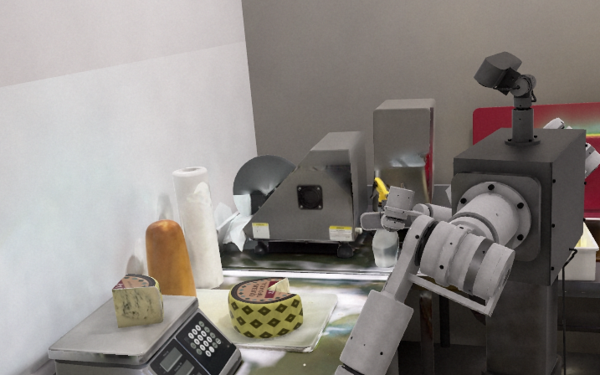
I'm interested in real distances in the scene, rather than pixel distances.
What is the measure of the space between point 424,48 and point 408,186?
660mm

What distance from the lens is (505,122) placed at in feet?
7.997

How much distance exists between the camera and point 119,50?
1.770 metres

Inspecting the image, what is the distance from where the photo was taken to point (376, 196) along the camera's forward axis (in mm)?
2165

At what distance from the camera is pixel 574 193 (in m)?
1.304

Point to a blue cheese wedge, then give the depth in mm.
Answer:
[125,304], 1422 mm

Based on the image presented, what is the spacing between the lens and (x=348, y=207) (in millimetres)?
2131

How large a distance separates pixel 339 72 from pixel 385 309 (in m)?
1.762

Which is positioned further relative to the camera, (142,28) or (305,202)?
(305,202)

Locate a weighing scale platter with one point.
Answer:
(79, 341)

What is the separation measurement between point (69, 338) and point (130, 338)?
0.472 ft

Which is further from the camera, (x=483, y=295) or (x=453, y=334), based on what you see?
(x=453, y=334)

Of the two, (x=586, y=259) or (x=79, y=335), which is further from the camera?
(x=586, y=259)

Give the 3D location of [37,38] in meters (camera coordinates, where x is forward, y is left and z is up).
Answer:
(1.448, 0.586, 0.331)

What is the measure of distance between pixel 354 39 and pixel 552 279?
1584 mm

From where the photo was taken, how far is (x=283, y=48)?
265.5cm

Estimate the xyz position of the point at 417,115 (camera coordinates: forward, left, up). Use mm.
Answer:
(2065, -371, 226)

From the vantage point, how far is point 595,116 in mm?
2345

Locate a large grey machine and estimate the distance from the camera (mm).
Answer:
(307,202), 2164 mm

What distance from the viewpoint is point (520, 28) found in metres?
2.382
